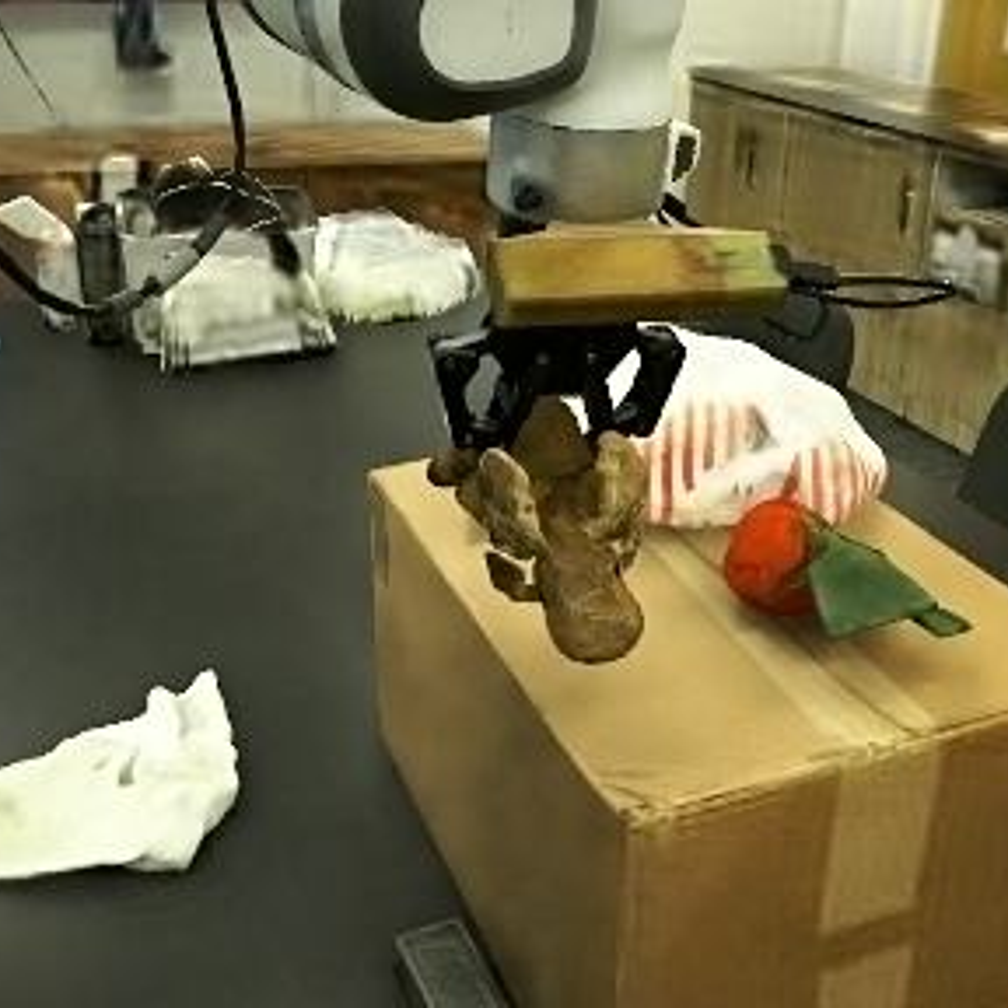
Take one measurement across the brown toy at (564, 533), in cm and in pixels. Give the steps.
Physical size: about 9.7 cm
Edges: (490, 578), (647, 484)
Apparent size = sqrt((647 - 490)^2 + (578 - 484)^2) = 183 px
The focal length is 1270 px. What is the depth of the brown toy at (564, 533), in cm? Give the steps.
Distance from the camera = focal length * physical size / apparent size = 1270 * 9.7 / 183 = 67.3 cm
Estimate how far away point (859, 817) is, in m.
0.714
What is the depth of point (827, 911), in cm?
73.8
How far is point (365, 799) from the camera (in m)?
1.059
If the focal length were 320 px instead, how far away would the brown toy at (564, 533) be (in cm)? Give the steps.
Distance from the camera = focal length * physical size / apparent size = 320 * 9.7 / 183 = 17.0 cm
